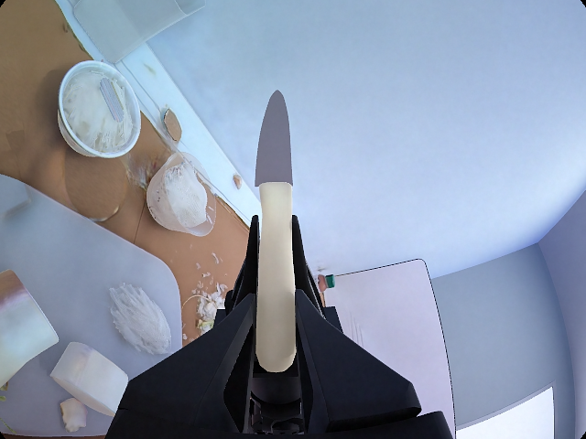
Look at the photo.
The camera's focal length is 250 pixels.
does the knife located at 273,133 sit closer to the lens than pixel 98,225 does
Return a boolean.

true

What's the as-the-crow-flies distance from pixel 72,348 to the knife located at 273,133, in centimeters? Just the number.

23.1

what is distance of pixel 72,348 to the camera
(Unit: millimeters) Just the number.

123

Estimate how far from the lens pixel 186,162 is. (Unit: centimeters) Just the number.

31.8

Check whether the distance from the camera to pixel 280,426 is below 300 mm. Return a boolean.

true

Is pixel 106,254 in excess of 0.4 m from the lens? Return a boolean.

false

